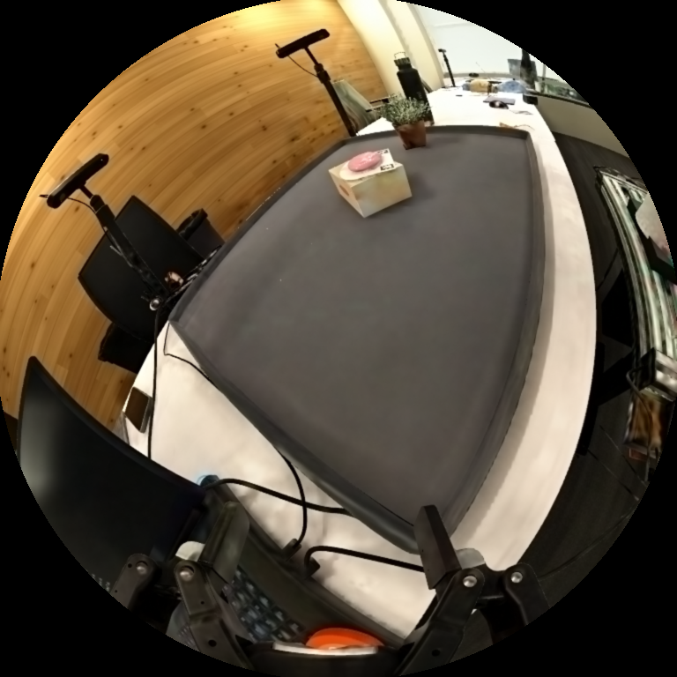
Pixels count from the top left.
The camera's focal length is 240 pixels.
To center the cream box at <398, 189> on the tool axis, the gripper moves 97 millimetres to the right and 262 millimetres up.
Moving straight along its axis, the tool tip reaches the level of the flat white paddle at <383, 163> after 271 millimetres.
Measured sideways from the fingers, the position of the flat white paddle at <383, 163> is 74 millimetres to the right.
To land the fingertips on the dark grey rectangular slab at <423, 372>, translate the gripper 78 millimetres to the right, 31 millimetres up and 107 millimetres forward.
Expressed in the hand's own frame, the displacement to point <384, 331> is 50 millimetres to the right, 59 millimetres up and 149 millimetres forward.
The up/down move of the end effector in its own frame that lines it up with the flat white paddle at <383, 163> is 307 millimetres up.
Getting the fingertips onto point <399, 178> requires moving 97 millimetres to the right, 276 millimetres up and 262 millimetres forward.
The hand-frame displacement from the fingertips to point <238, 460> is 111 millimetres to the left, 85 millimetres down and 118 millimetres forward.
